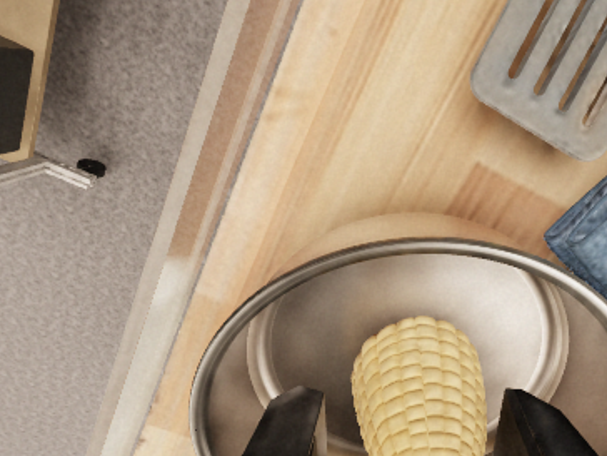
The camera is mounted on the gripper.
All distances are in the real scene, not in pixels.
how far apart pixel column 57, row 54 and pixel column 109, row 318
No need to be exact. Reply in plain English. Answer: Roughly 52 centimeters.
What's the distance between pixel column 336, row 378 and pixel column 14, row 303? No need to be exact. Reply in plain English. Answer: My estimate is 102 centimeters.
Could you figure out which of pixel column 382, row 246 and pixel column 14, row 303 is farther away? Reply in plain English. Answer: Pixel column 14, row 303, I'd say.
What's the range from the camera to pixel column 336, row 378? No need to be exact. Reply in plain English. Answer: That's 11 centimeters.
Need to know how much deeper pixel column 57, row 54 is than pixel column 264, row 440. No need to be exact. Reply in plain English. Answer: 64 centimeters farther.
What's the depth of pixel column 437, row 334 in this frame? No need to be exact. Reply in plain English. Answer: It's about 9 centimeters away.
